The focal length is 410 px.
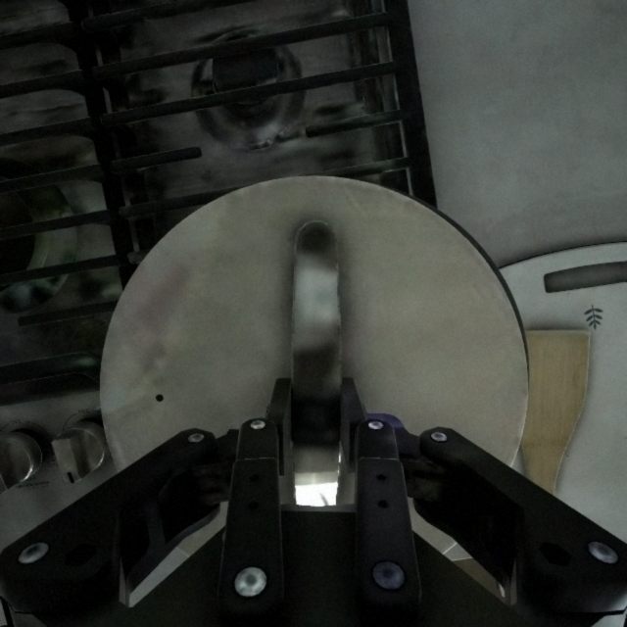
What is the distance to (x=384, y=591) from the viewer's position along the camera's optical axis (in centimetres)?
7.3

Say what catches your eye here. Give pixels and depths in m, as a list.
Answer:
- stove knob (77,459): 0.328 m
- hob grate (406,82): 0.306 m

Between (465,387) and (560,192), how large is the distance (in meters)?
0.256

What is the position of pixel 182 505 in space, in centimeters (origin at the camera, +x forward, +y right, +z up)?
(13.0, -4.1, -6.0)

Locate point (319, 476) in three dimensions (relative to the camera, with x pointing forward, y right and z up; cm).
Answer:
(17.1, 0.3, -6.8)

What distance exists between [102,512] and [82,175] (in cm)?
29.7

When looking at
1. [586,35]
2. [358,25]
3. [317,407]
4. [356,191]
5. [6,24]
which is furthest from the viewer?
[6,24]

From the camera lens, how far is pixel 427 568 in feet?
0.285

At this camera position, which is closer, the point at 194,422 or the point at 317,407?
the point at 317,407

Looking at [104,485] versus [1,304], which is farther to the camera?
[1,304]

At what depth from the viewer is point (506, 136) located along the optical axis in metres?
0.352

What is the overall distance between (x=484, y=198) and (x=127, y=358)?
0.310 metres

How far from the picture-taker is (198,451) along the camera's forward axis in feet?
0.392

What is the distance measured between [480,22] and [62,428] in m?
0.500

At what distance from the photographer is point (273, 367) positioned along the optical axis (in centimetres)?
19.1

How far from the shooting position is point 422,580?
0.084m

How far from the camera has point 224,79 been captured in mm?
333

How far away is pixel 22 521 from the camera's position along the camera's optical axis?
376 mm
